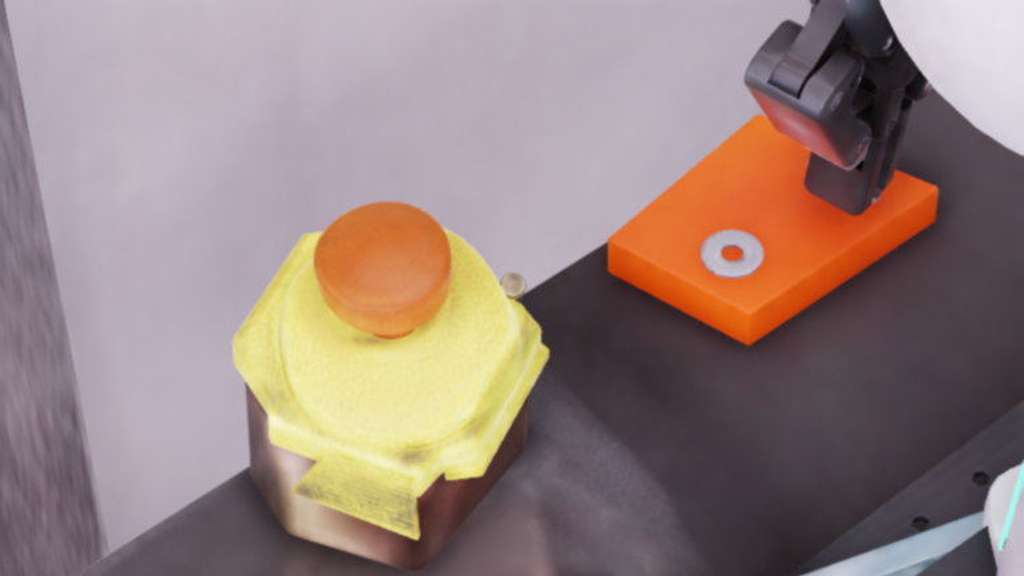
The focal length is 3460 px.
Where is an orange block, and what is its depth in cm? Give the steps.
Position in the image: (758, 166)
Endpoints: (710, 154), (826, 293)
Span in pixels = √((826 - 710)² + (293 - 154)²) = 181 px
Actual span ≈ 6.1 cm
Distance from the camera = focal length · actual span / span in pixels = 3460 · 6.1 / 181 = 116.6 cm
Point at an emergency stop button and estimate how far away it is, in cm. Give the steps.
Position in the image: (361, 335)
Endpoints: (286, 530), (476, 251)
Span in pixels = √((476 - 286)² + (530 - 251)²) = 338 px
Actual span ≈ 10.4 cm
Distance from the camera = focal length · actual span / span in pixels = 3460 · 10.4 / 338 = 106.5 cm
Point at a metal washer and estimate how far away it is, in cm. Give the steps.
Position in the image: (733, 238)
Endpoints: (701, 254), (763, 254)
Span in pixels = 763 - 701 = 62 px
Actual span ≈ 1.9 cm
Distance from the camera = focal length · actual span / span in pixels = 3460 · 1.9 / 62 = 106.0 cm
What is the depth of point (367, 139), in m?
1.78
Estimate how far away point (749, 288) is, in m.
1.09
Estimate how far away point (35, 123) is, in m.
1.55
